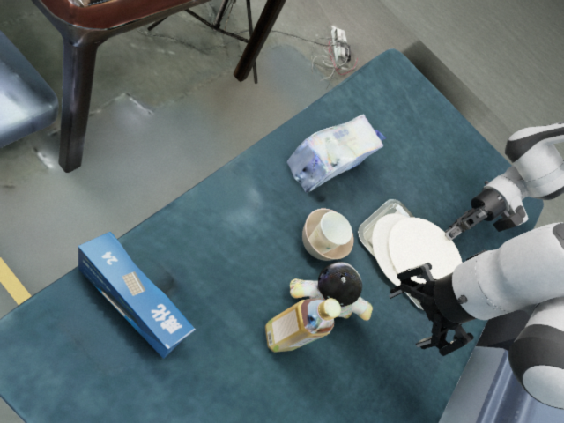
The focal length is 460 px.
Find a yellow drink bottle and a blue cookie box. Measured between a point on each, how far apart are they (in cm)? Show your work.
Yellow drink bottle: pixel (278, 330), depth: about 84.2 cm
Blue cookie box: pixel (136, 290), depth: about 73.5 cm
Difference across the image: about 24.4 cm
Depth difference = 84.2 - 73.5 = 10.7 cm
Distance = sqrt(difference across the image^2 + depth difference^2) = sqrt(24.4^2 + 10.7^2) = 26.6 cm
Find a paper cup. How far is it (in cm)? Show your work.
Location: (333, 226)
Opposite edges: (320, 223), (341, 244)
Size in pixels = sqrt((341 - 320)^2 + (244 - 223)^2) = 30 px
Physical size: about 6.4 cm
Depth = focal length * physical size / size in pixels = 460 * 6.4 / 30 = 98.1 cm
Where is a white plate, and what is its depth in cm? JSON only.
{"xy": [383, 261], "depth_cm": 107.3}
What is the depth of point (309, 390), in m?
0.882
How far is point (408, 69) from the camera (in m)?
1.517
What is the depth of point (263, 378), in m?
0.855
